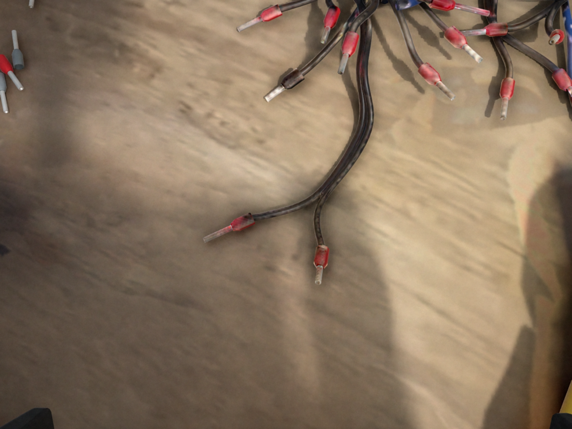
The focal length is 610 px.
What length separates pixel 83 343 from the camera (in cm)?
17.6

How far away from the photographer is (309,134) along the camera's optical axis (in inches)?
7.56

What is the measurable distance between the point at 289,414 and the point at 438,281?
0.187ft

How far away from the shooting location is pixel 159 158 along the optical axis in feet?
0.630

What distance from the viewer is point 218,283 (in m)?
0.179

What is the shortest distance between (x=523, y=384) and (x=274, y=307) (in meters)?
0.072

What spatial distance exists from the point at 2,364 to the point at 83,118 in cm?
8.0

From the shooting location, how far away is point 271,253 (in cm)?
18.1

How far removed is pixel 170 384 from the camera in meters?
0.171

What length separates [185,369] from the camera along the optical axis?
0.172 metres

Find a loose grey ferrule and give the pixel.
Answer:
(18, 61)

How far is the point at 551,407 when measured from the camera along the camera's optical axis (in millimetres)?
165

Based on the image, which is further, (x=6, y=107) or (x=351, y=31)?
(x=6, y=107)

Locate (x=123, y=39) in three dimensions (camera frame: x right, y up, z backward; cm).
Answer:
(-5.5, 6.0, -20.6)

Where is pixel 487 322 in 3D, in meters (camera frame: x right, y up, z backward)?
(0.057, -0.031, -0.172)

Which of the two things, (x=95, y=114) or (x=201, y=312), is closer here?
(x=201, y=312)
